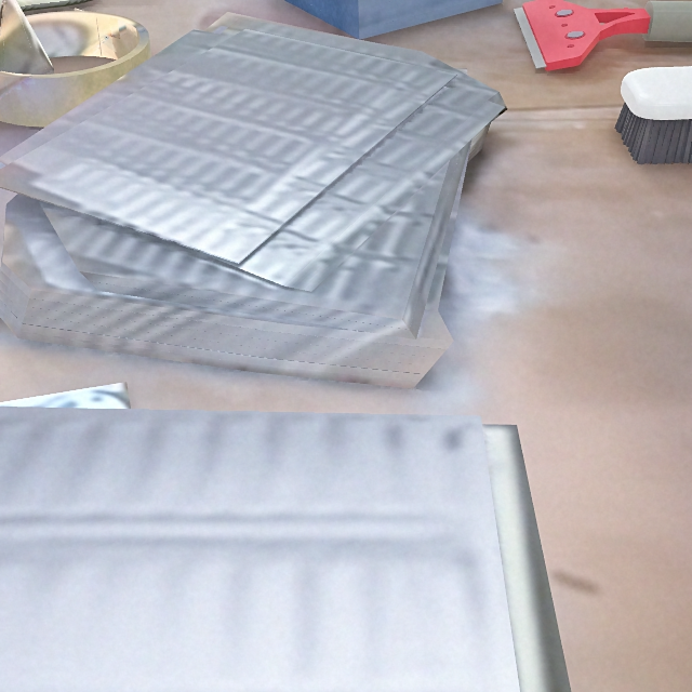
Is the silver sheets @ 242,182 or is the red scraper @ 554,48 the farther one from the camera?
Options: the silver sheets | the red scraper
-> the red scraper
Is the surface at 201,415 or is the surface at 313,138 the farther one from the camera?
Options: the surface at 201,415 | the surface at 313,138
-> the surface at 313,138
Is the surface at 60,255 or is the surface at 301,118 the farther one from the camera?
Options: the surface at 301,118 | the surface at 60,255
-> the surface at 301,118
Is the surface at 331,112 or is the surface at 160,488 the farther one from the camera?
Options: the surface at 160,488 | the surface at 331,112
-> the surface at 331,112
